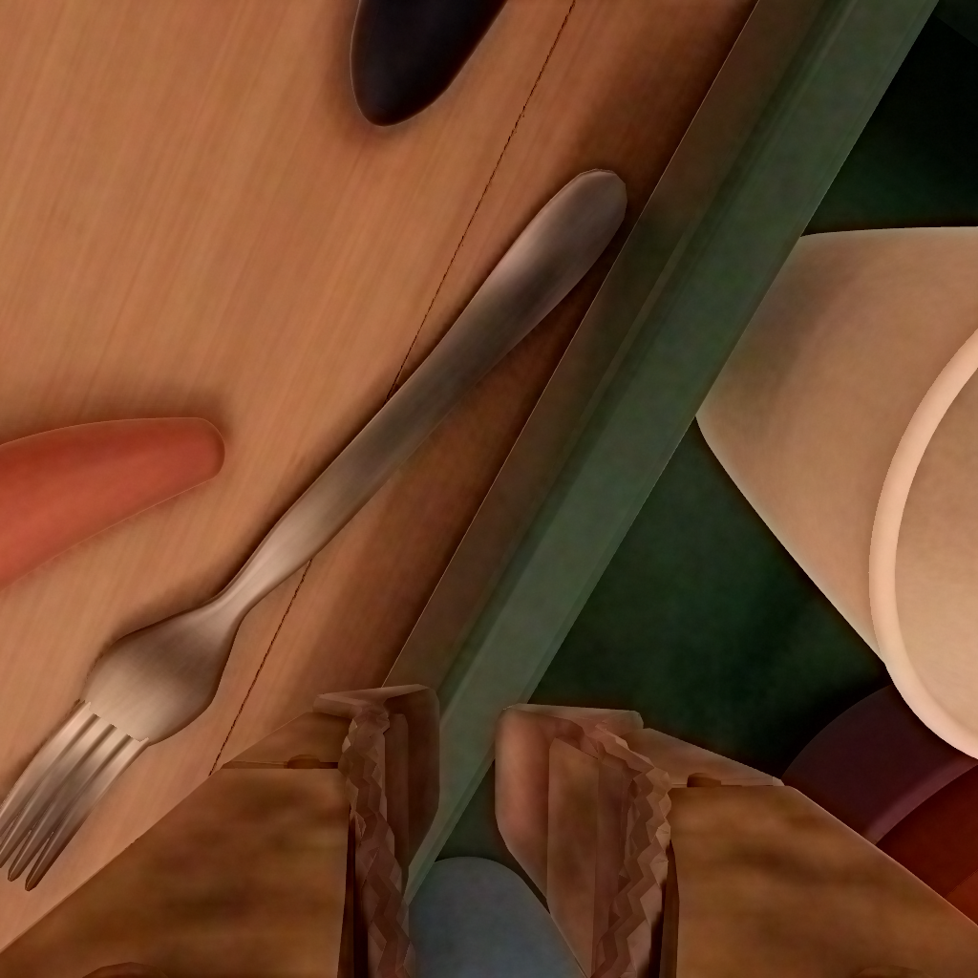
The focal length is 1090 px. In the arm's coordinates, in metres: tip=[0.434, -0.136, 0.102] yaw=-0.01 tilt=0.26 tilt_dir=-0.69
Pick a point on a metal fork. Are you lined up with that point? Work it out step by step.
Metal fork: pixel (77, 765)
Going straight down, the gripper lands at: (381, 468)
Error right in the picture ≈ -0.073 m
Error up in the picture ≈ -0.067 m
Picture right, in the arm's axes = (cos(yaw), sin(yaw)) = (cos(-0.01), sin(-0.01)) = (1.000, -0.010)
Picture up, in the arm's axes = (-sin(yaw), cos(yaw)) = (0.010, 1.000)
Move = error right × picture right + error up × picture up = -0.073 × (1.000, -0.010) + (-0.067) × (0.010, 1.000) = (-0.074, -0.066) m
Goal = tip + move = (0.434, -0.136) + (-0.074, -0.066) = (0.360, -0.202) m
Distance to move = √((-0.074)² + (-0.066)²) = 0.099 m
Lined up (within 0.02 m)? 0.099 ≥ 0.02, so no
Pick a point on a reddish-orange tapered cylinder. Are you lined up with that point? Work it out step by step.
Reddish-orange tapered cylinder: pixel (126, 464)
Going straight down, the gripper lands at: (381, 468)
Error right in the picture ≈ -0.052 m
Error up in the picture ≈ 0.011 m
Picture right, in the arm's axes = (cos(yaw), sin(yaw)) = (cos(-0.01), sin(-0.01)) = (1.000, -0.010)
Picture up, in the arm's axes = (-sin(yaw), cos(yaw)) = (0.010, 1.000)
Move = error right × picture right + error up × picture up = -0.052 × (1.000, -0.010) + 0.011 × (0.010, 1.000) = (-0.052, 0.012) m
Goal = tip + move = (0.434, -0.136) + (-0.052, 0.012) = (0.382, -0.124) m
Distance to move = √((-0.052)² + 0.012²) = 0.053 m
Lined up (within 0.02 m)? 0.053 ≥ 0.02, so no
